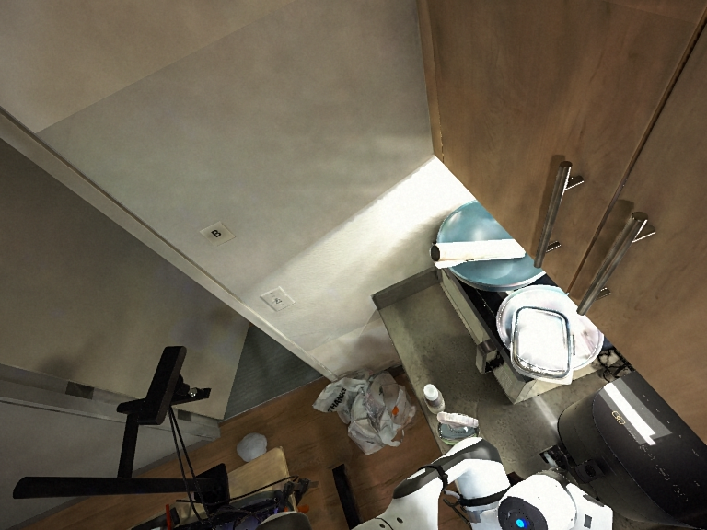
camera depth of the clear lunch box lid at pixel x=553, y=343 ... 0.74 m
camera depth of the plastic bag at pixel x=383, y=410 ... 1.52 m
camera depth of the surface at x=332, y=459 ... 1.79 m
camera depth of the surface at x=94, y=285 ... 1.42 m
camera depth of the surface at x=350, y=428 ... 1.53 m
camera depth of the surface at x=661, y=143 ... 0.26 m
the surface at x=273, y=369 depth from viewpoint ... 2.21 m
